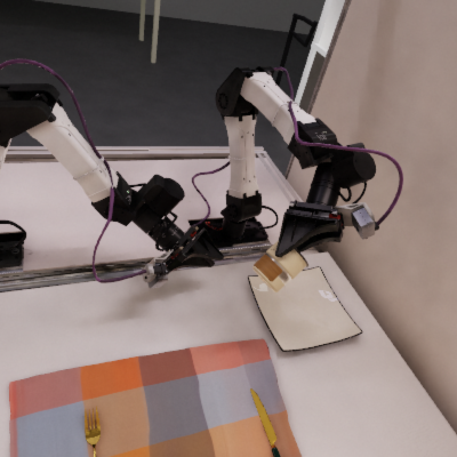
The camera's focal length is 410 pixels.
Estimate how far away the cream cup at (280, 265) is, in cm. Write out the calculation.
Actual span ≈ 8.3 cm
Edge pixels: (264, 282), (296, 249)
Apparent span = √((296 - 264)² + (282 - 249)²) = 46 px
Distance = focal length × actual span / apparent span = 410 × 8.3 / 46 = 74.0 cm
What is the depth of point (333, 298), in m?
1.027
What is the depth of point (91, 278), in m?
0.945
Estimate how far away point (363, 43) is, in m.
1.030
